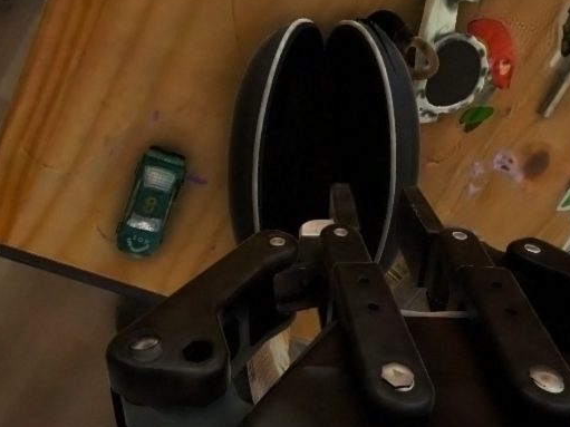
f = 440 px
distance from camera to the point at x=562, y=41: 28 cm.
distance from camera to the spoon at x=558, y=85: 29 cm.
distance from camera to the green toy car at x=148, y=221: 26 cm.
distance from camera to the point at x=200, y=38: 24 cm.
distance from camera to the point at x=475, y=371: 8 cm.
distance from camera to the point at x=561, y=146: 31 cm.
